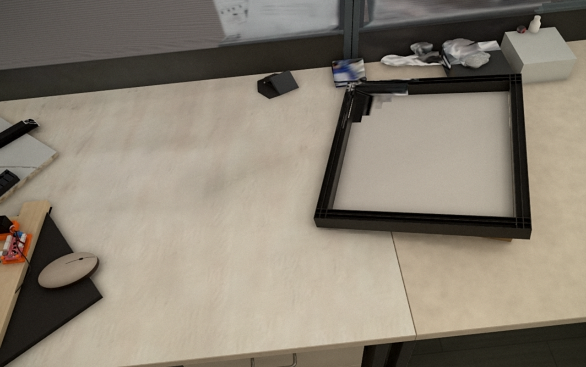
Q1. Give me a length estimate for the stand at column 267, row 85. I need it in centimetres. A rough figure will do.
A1. around 10 cm

Q2. Tell me if the stand at column 267, row 85 would slide into a 3 cm opening without touching the sides. (Y/N)
A2. N

Q3. how wide the mouse at column 84, row 268 is? I need it in centimetres. A rough figure will do.
A3. around 6 cm

Q4. For this image, determine the depth of the black profile at column 5, row 136. I need it in centimetres. A rough figure will do.
A4. around 118 cm

